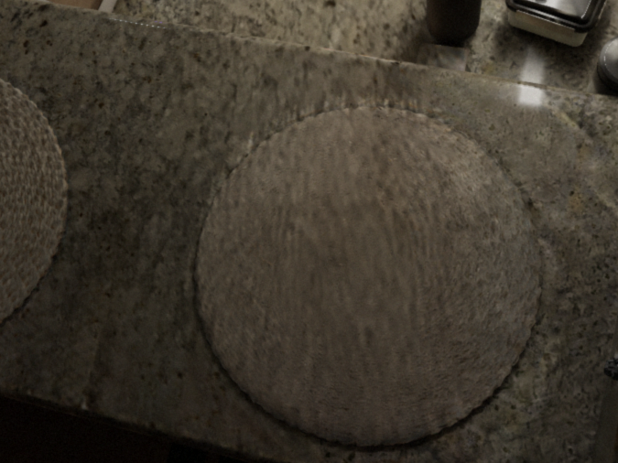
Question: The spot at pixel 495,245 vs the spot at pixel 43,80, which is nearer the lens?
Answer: the spot at pixel 495,245

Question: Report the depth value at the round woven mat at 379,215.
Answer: 969 millimetres

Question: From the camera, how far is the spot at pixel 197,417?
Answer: 946 millimetres

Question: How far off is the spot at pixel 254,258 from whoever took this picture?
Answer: 979 millimetres

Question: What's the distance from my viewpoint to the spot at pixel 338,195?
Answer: 982 millimetres

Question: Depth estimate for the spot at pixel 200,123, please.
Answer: 1036 millimetres

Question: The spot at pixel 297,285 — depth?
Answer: 963 millimetres

